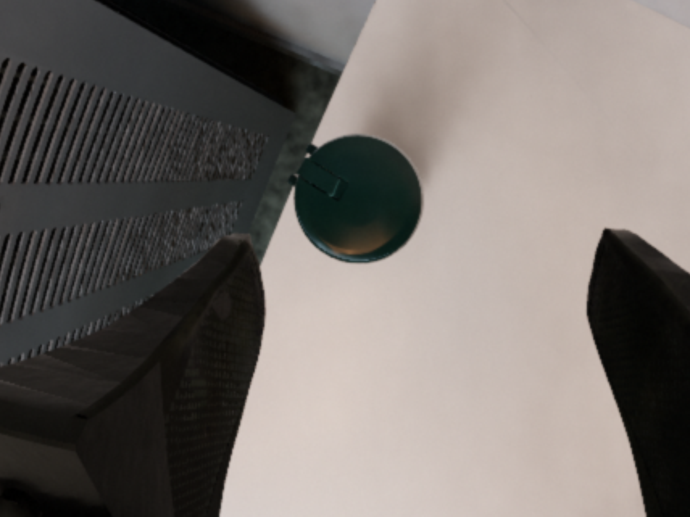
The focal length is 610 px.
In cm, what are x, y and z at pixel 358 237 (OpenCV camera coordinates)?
(0.4, -0.6, 16.6)

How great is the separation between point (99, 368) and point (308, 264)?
7.90 inches

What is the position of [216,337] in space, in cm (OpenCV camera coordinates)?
(-2.2, 1.4, 10.3)

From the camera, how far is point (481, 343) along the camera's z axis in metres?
0.270

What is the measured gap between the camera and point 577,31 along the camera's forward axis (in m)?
0.245

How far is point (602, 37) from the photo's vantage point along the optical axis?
244mm

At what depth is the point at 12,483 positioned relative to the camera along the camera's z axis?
2.40 inches

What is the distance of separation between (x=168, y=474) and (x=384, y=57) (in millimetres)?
218

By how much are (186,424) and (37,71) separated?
296mm

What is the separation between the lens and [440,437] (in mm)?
279

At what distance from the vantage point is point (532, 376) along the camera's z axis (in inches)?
10.63

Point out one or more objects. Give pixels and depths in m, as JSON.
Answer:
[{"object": "small seasoning bottle", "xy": [369, 198], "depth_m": 0.164}]

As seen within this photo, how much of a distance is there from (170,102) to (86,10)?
0.600 feet

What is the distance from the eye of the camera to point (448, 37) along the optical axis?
0.826ft

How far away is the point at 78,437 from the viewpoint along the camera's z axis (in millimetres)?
55
